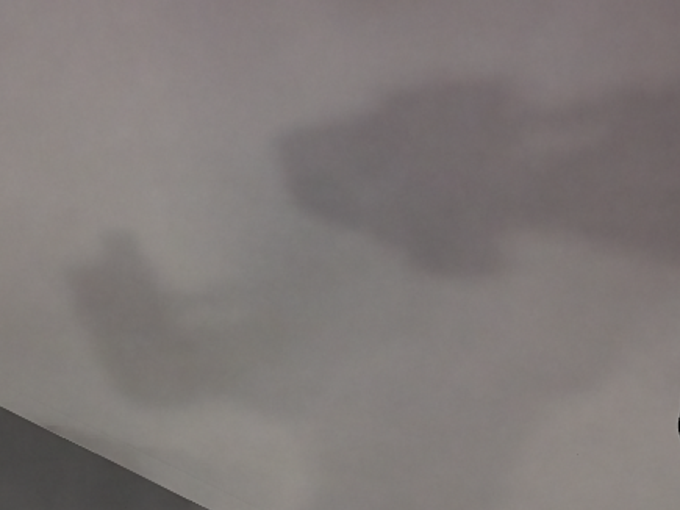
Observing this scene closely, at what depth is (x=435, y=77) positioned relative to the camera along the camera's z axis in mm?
135

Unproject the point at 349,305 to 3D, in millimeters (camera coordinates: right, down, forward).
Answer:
(3, 15, 190)

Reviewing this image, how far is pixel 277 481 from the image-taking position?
0.272 metres

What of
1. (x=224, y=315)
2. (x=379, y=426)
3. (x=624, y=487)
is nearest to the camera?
(x=224, y=315)

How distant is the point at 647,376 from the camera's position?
0.228m

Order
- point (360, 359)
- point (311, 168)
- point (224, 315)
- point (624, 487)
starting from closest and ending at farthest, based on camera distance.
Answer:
point (311, 168) → point (224, 315) → point (360, 359) → point (624, 487)

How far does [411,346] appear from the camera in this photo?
20.7cm

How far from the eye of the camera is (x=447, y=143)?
14.8 cm

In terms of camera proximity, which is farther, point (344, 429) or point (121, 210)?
point (344, 429)

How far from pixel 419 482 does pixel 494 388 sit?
0.245 ft

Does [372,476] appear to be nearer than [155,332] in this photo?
No

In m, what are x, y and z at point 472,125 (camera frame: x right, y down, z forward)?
(0.030, -0.029, 0.145)

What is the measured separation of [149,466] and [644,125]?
212 mm

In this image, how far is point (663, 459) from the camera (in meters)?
0.278

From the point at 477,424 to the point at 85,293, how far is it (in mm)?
148

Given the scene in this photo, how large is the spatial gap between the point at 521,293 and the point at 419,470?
0.114 metres

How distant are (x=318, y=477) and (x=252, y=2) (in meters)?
0.206

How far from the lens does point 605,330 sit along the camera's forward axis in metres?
0.207

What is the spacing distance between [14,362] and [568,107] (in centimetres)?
17.4

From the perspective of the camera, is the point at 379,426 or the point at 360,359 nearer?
the point at 360,359

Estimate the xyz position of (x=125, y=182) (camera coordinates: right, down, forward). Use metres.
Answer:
(-0.050, -0.017, 0.151)

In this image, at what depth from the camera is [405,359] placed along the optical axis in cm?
21.2

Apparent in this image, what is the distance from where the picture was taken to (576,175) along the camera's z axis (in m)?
0.158
